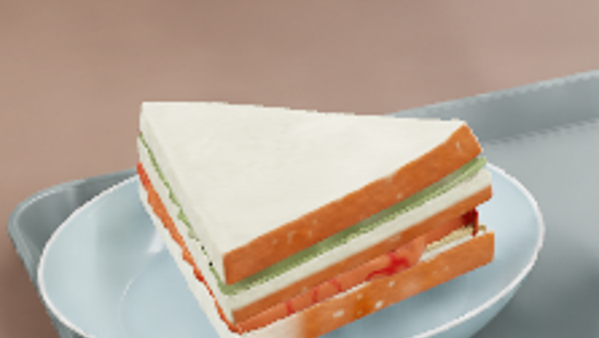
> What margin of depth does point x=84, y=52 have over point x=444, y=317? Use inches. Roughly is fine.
11
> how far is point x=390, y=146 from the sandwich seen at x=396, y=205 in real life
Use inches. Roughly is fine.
1
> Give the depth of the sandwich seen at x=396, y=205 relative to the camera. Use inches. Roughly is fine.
45
